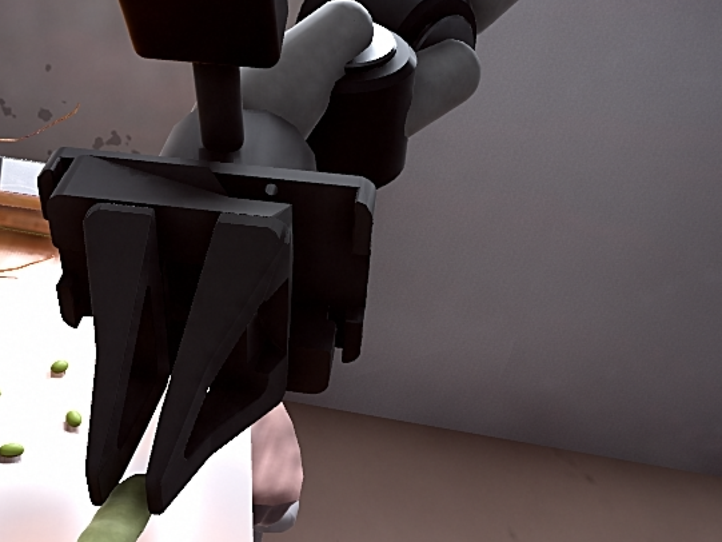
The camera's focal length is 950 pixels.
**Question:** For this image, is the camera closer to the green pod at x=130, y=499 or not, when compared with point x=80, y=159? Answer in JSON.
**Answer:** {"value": true}

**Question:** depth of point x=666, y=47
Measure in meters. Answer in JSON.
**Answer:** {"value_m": 1.772}

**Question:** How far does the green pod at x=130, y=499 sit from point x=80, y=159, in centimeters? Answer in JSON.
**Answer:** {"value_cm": 10.7}

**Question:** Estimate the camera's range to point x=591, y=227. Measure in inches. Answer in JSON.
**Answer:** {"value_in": 74.8}

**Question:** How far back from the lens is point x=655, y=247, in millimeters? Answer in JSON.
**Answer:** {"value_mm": 1933}

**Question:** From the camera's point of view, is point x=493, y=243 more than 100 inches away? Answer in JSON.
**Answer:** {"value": false}

